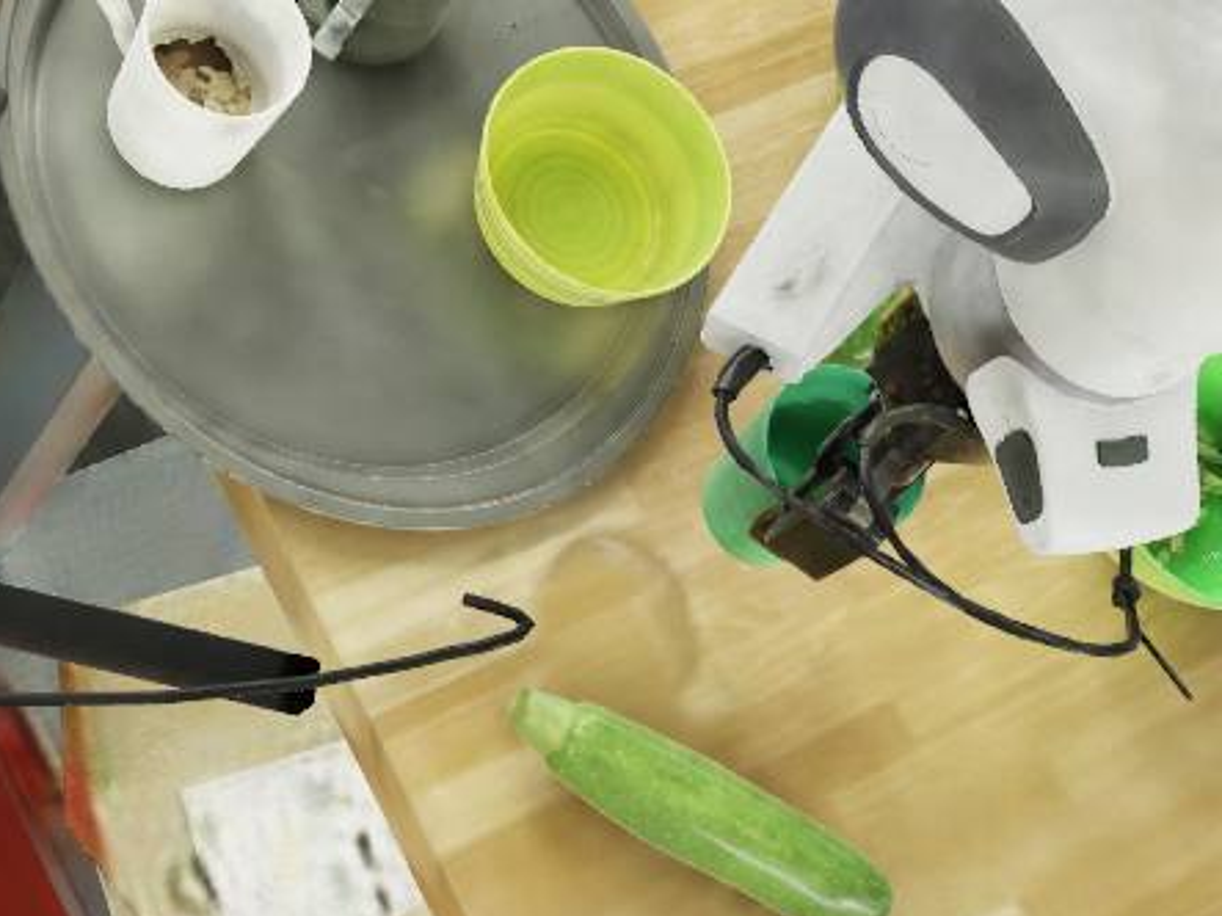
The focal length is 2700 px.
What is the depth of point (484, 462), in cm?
119.3
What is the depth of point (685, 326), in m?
1.238
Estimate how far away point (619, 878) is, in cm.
116.4
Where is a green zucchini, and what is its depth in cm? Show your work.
Location: (586, 760)
Edges: (507, 709), (890, 914)
Size in the image = √((890 - 507)² + (914 - 709)²) = 434 px
Physical size ≈ 19.0 cm
Distance = focal length × physical size / size in the image = 2700 × 19.0 / 434 = 118.2 cm
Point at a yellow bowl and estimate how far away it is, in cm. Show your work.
Location: (611, 125)
Edges: (602, 47), (602, 306)
Size in the image = 306 - 47 = 259 px
Physical size ≈ 12.1 cm
Distance = focal length × physical size / size in the image = 2700 × 12.1 / 259 = 126.1 cm
